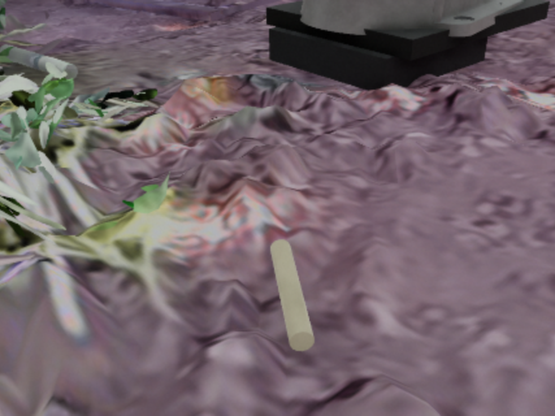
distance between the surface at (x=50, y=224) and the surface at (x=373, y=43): 307 millimeters.
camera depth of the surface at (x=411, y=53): 451 millimeters.
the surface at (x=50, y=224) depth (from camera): 268 millimeters.
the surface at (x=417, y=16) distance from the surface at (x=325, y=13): 75 millimeters.
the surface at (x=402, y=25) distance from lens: 474 millimeters.
